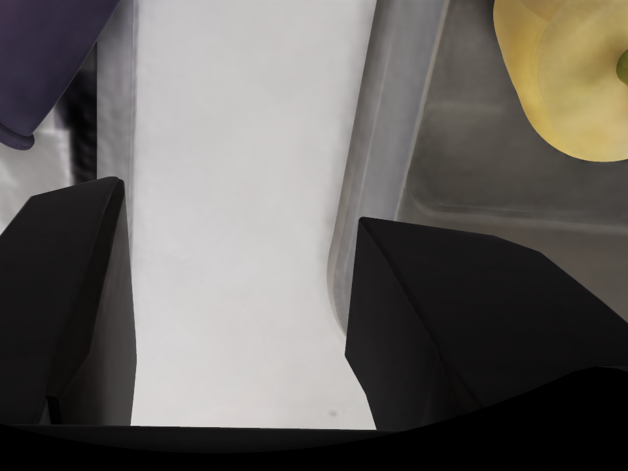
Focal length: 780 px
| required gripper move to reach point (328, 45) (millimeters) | 20 right, then 2 up, then 82 forward |
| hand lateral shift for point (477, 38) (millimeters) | 72 right |
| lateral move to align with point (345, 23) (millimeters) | 23 right |
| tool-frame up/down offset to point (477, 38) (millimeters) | 15 down |
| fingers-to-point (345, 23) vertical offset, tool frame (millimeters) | 7 up |
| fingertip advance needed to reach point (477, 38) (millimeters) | 145 |
